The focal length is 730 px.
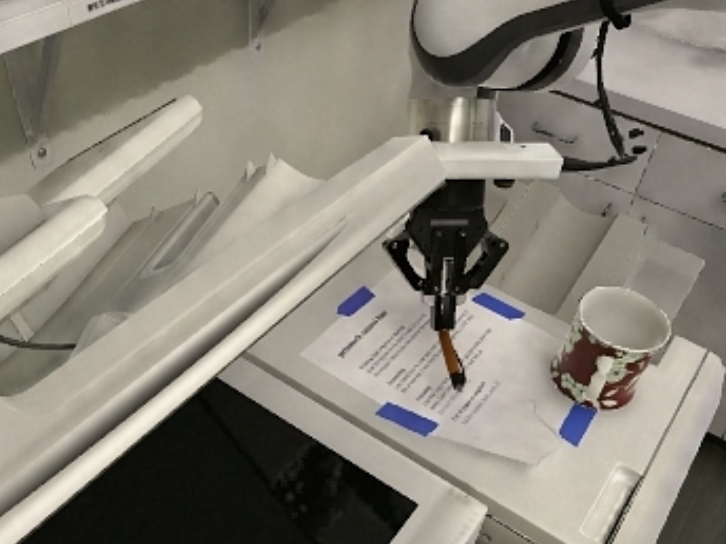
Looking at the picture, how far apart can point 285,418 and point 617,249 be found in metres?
0.546

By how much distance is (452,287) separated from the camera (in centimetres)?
76.7

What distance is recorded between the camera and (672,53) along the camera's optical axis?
1.857 meters

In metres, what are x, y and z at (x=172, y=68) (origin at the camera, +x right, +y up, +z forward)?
(-0.251, 0.259, 0.986)

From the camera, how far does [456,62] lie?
1.963ft

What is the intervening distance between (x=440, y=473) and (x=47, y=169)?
0.576 metres

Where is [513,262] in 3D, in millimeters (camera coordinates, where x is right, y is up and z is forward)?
(206, 7, 1030)

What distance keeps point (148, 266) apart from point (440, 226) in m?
0.306

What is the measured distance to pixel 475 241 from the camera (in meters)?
0.766

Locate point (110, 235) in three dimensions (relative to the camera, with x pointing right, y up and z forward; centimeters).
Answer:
(-24.9, 3.3, 71.8)

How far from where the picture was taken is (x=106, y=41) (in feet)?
2.881

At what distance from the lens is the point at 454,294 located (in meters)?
0.768

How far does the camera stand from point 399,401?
0.753 metres

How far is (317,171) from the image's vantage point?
1.419 meters

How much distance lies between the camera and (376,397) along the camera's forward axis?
29.71 inches

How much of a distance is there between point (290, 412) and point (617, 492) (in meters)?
0.333
